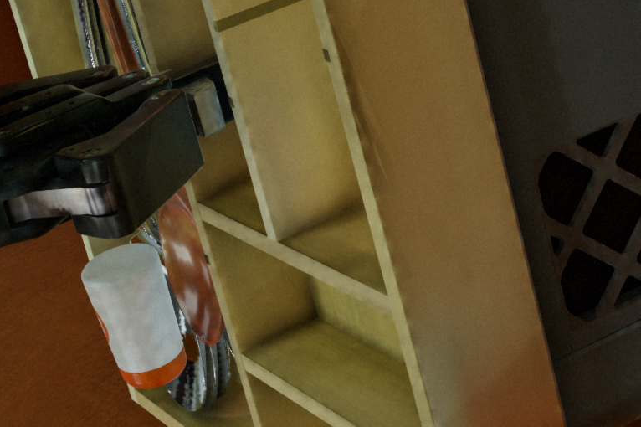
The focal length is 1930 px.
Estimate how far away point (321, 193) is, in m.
0.644
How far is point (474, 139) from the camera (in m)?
0.568
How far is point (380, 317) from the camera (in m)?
0.674
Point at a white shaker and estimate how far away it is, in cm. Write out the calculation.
Pixel: (154, 357)
Edges: (112, 248), (166, 383)
Apparent span = √((166 - 112)² + (383 - 248)²) = 145 px
Actual span ≈ 6.1 cm
Distance from the camera = focal length · actual span / apparent span = 1930 · 6.1 / 145 = 81.2 cm
